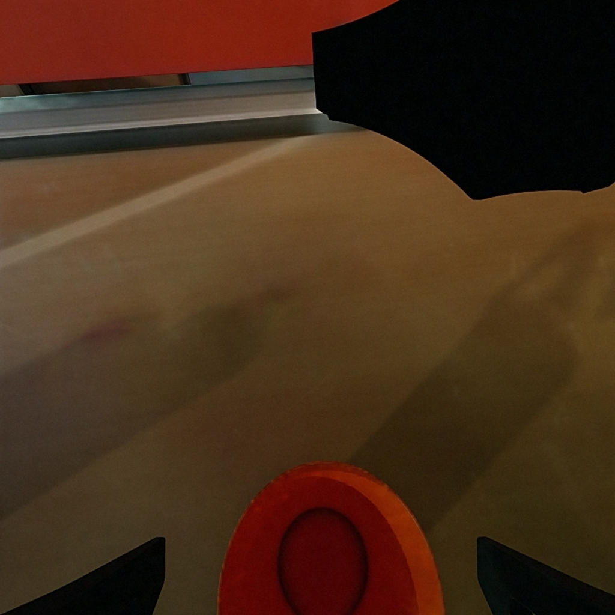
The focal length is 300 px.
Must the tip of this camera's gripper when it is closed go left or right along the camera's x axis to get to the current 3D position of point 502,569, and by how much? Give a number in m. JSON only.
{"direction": "right", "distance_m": 0.049}

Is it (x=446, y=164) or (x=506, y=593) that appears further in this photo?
(x=506, y=593)

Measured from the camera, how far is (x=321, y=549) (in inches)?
6.67

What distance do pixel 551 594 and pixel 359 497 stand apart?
8.7 cm

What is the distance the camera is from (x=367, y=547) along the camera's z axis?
0.544ft

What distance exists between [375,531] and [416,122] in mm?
185

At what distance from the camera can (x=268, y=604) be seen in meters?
0.14

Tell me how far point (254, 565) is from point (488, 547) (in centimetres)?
9.8

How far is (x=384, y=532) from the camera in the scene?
14.0cm

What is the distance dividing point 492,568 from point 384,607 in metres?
0.08

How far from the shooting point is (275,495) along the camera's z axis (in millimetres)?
128

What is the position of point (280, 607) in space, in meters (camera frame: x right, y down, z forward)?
(-0.013, 0.148, 0.146)

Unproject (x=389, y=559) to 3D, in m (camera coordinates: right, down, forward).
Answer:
(0.038, 0.118, 0.139)

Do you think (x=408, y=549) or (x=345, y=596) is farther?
(x=345, y=596)

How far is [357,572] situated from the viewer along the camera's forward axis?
0.16m

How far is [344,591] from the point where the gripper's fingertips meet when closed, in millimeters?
99

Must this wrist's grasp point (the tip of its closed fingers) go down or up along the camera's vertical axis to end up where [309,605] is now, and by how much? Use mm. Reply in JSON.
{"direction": "down", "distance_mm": 78}

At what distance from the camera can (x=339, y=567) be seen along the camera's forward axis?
0.541 ft

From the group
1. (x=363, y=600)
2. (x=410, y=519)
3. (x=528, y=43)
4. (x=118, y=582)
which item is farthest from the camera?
(x=363, y=600)

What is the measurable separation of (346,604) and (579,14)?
22.2 cm

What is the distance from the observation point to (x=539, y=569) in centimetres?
7.1

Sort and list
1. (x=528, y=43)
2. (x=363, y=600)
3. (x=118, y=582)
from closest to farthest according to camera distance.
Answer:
(x=528, y=43)
(x=118, y=582)
(x=363, y=600)

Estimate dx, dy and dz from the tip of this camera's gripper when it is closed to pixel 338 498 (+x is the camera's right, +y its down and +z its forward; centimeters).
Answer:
(1.2, 2.4, 6.6)

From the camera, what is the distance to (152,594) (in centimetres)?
8.6

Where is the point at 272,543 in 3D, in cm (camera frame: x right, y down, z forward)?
(-1.8, 12.5, 15.7)

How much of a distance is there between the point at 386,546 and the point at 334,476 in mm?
46

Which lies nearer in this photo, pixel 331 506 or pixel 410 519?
pixel 410 519
